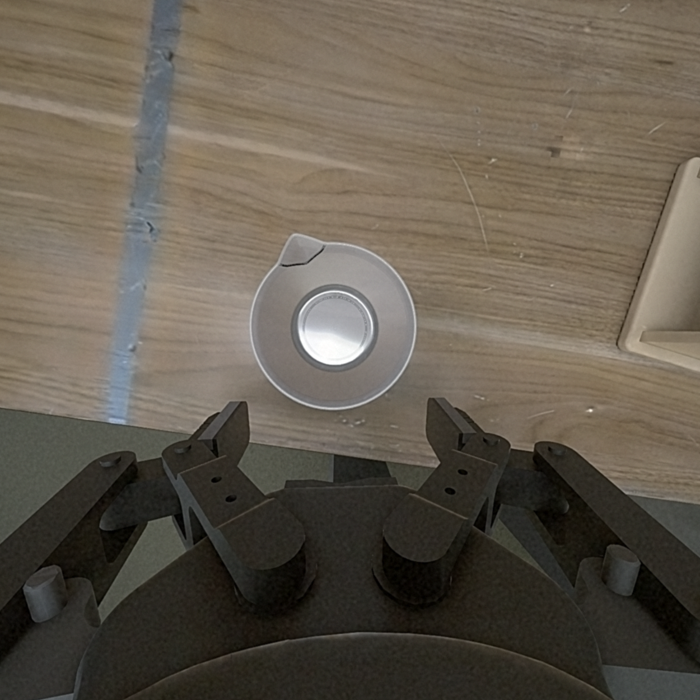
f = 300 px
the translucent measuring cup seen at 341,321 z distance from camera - 23.0 cm
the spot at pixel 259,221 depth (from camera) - 22.4 cm
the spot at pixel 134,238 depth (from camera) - 22.1 cm
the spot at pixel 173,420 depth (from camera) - 23.1 cm
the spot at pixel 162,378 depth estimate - 22.9 cm
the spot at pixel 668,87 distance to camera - 23.1 cm
